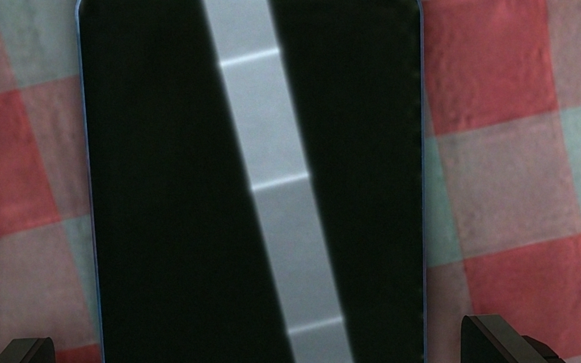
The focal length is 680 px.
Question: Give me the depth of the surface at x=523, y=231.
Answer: 16.1 centimeters

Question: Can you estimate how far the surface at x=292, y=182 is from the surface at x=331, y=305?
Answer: 3.0 centimeters

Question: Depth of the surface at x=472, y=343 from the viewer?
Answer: 13.8 centimeters

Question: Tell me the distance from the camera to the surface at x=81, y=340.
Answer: 15.9 centimeters

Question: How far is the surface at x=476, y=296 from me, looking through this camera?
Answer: 16.3 centimeters

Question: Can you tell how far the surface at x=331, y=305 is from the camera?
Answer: 15.3 centimeters

